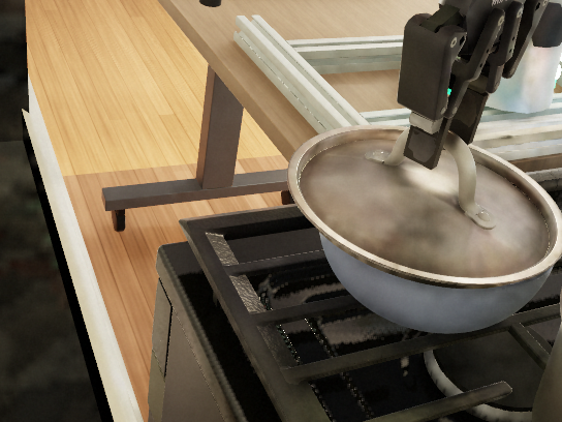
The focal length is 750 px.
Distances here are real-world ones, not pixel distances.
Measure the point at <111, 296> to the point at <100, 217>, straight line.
31.7 cm
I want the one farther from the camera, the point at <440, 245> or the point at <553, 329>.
the point at <553, 329>
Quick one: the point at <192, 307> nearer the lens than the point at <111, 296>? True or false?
true
